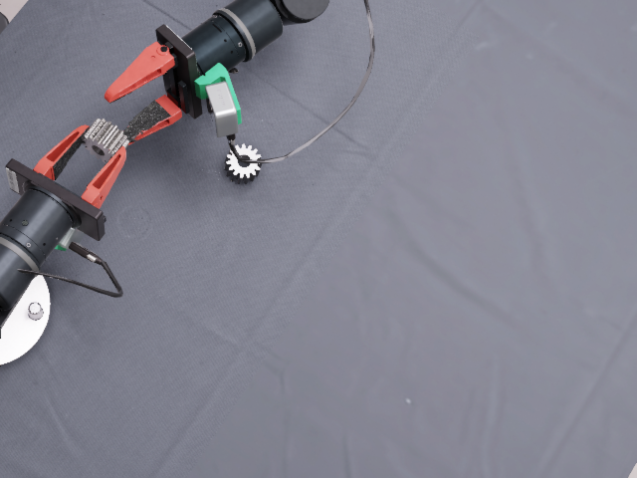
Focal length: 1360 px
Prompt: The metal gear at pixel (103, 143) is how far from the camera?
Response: 135 centimeters

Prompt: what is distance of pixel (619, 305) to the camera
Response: 162 centimeters

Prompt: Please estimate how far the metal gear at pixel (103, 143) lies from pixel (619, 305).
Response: 66 centimeters

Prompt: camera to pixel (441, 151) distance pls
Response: 163 centimeters

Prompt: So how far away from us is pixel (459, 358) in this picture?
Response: 157 centimeters

